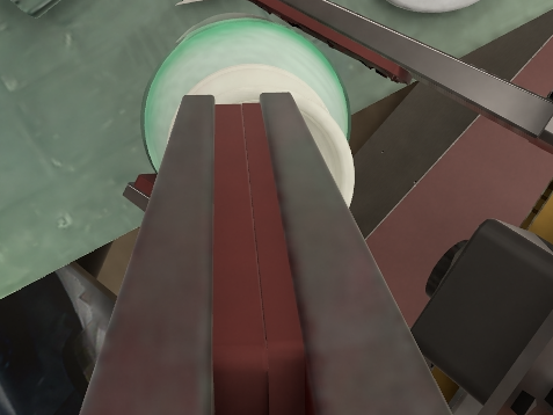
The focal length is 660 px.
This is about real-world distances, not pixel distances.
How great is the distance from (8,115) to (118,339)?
0.261 meters

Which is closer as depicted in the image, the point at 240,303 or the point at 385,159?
the point at 240,303

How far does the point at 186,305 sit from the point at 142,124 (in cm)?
11.5

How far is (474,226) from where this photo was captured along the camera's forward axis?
778 millimetres

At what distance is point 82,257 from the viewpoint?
1.753 ft

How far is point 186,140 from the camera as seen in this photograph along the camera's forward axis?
0.197 ft

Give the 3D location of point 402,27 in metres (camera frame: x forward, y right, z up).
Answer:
(0.273, 0.052, 0.074)

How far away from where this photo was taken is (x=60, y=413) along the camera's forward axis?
41.0 cm

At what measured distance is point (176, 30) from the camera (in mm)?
266

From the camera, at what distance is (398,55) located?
0.136 m

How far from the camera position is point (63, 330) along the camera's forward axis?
1.416 feet

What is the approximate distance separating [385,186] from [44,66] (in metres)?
0.605

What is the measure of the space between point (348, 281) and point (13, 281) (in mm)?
282

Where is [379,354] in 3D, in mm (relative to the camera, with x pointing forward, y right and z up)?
(34, 5, -7)

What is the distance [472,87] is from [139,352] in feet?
0.372

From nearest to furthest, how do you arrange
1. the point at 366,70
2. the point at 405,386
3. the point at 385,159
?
1. the point at 405,386
2. the point at 366,70
3. the point at 385,159

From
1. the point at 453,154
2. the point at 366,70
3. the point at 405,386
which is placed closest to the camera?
the point at 405,386

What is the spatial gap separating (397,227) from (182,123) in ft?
2.373

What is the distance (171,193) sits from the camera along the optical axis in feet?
0.165

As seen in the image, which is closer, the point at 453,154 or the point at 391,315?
the point at 391,315

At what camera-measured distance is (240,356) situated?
35 mm

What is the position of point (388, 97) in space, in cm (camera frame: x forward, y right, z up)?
(103.1, 17.3, 16.9)

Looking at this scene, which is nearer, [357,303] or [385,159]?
[357,303]
